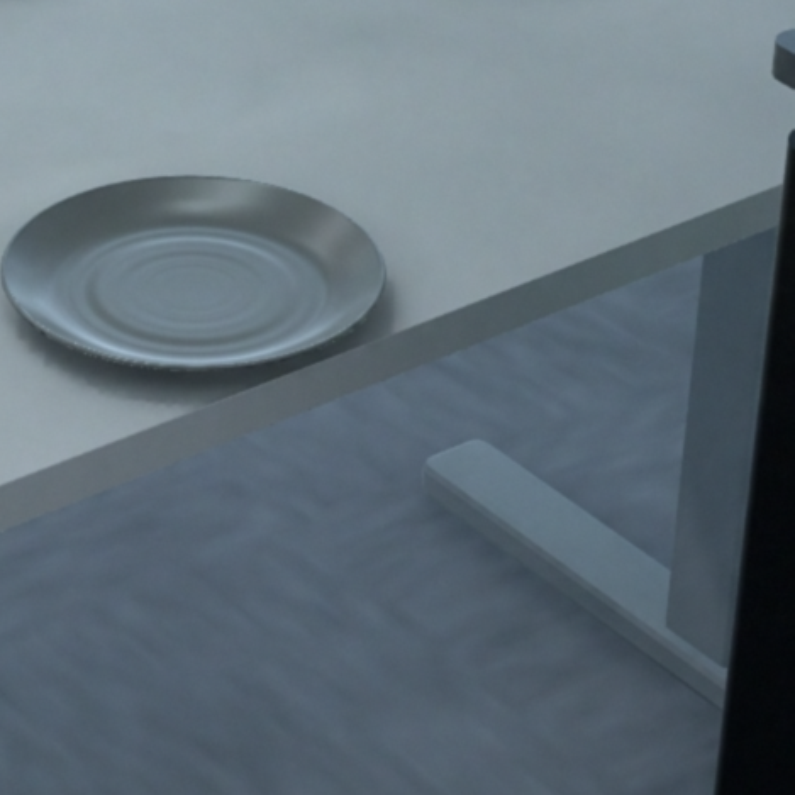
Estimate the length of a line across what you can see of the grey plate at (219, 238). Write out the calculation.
Actual span ≈ 18.3 cm
Edge pixels: (0, 272), (386, 272)
Span in pixels = 386 - 0 = 386 px
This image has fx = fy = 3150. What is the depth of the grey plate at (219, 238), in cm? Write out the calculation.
Distance from the camera = focal length * actual span / span in pixels = 3150 * 18.3 / 386 = 149.3 cm
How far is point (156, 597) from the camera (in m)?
2.577
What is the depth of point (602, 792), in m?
2.363
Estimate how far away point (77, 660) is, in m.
2.503
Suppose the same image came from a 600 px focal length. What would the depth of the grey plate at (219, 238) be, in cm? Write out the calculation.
Distance from the camera = focal length * actual span / span in pixels = 600 * 18.3 / 386 = 28.4 cm
